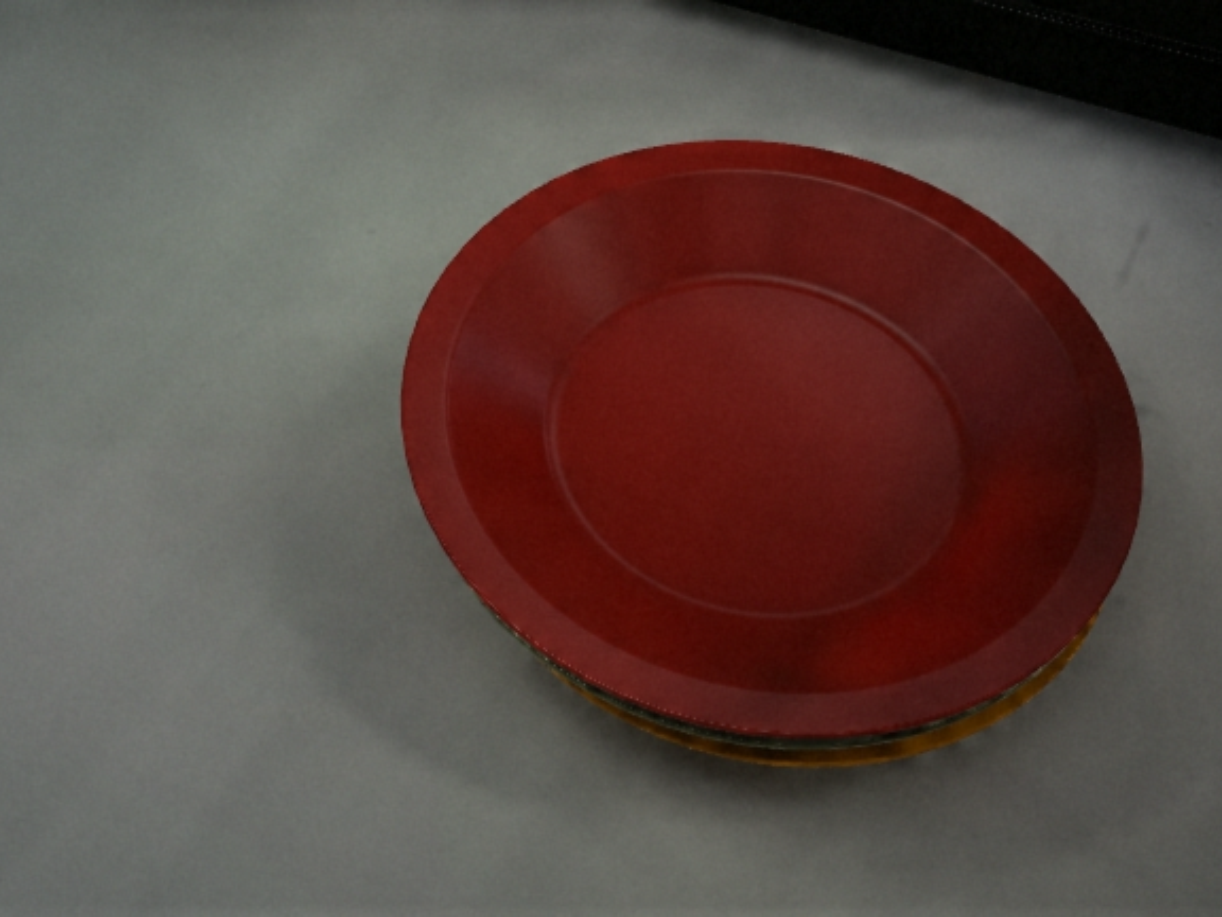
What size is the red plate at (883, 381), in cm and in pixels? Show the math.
Actual size ≈ 17.4 cm
Edge pixels: (403, 439), (1140, 439)
Size in pixels = 1140 − 403 = 737 px
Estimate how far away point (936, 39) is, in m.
0.42
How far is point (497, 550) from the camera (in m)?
0.26
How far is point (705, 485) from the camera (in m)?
0.29
